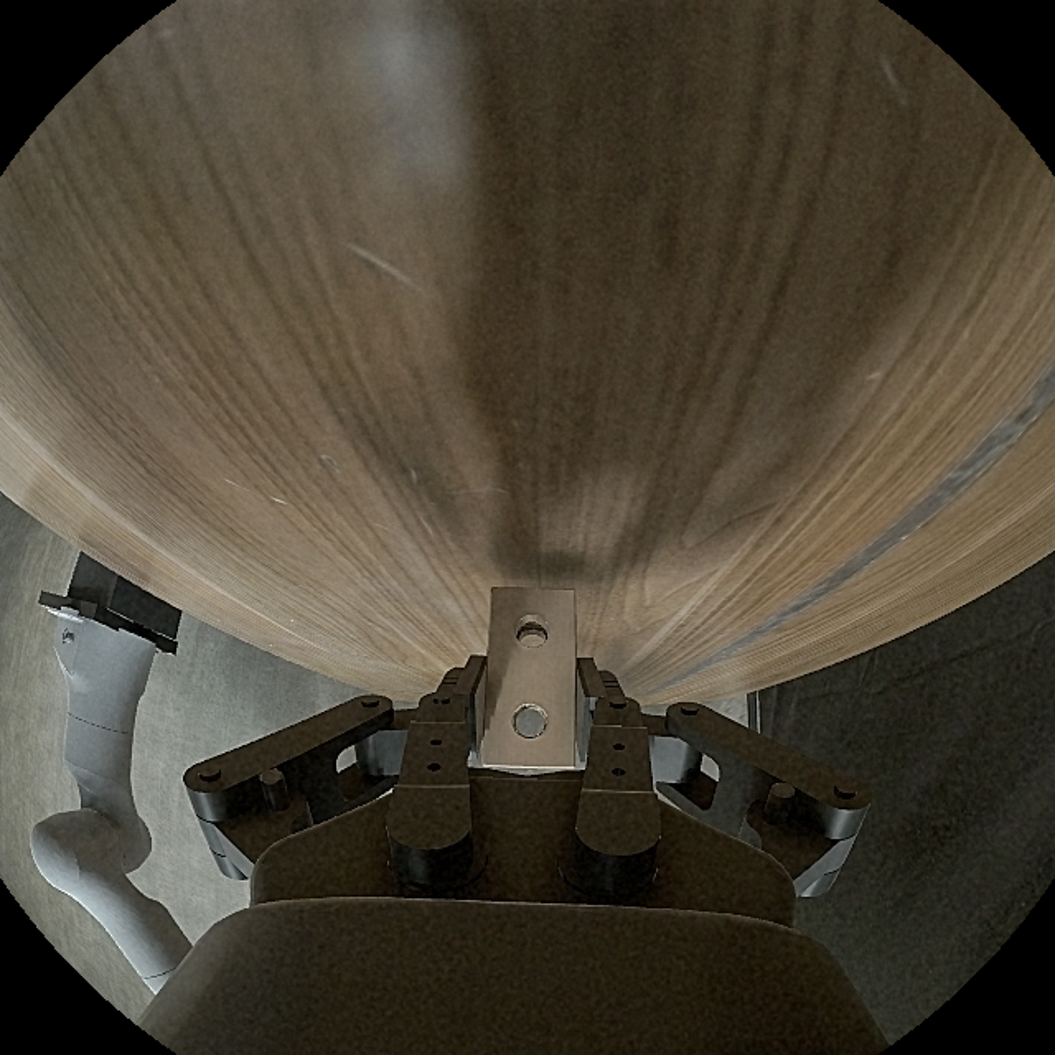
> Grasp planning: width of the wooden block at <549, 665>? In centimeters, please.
2.9 centimeters.
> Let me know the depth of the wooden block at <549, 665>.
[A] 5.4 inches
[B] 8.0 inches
[A] 5.4 inches
